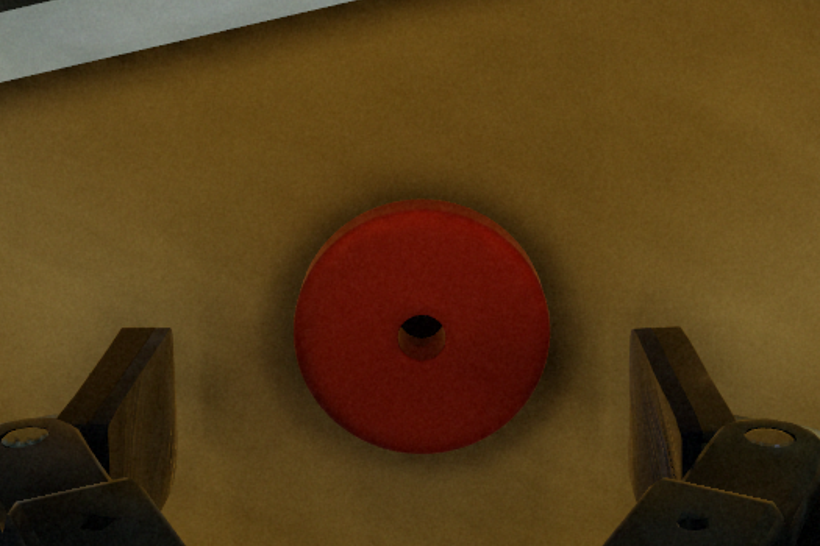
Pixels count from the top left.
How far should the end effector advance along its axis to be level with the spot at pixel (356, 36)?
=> Roughly 0.7 cm ahead of the tips.
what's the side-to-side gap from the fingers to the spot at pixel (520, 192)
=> 1.7 cm right, roughly.
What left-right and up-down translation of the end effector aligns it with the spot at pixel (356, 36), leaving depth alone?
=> 0.7 cm left and 5.0 cm up should do it.
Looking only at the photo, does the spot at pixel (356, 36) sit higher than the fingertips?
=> Yes.
